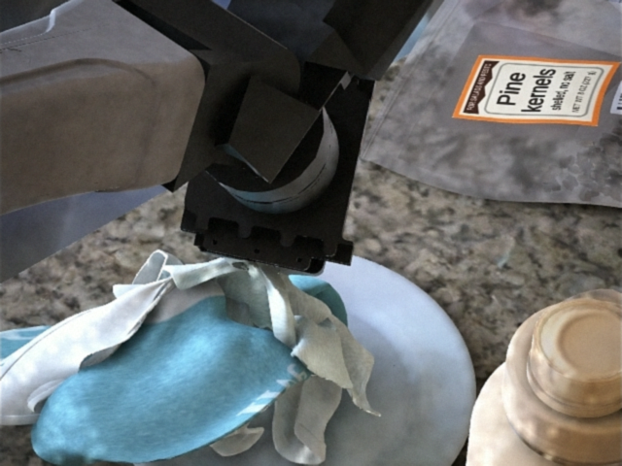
Prompt: How distant is pixel (548, 373) from the towel at (160, 374) (meters)? Answer in JSON.
Response: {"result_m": 0.25}

Prompt: How distant is pixel (29, 329) from pixel (369, 335) (meters)? Answer in JSON.
Response: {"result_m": 0.18}

Prompt: How distant is pixel (351, 443) from pixel (28, 299) (meters)? Answer in JSON.
Response: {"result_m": 0.20}

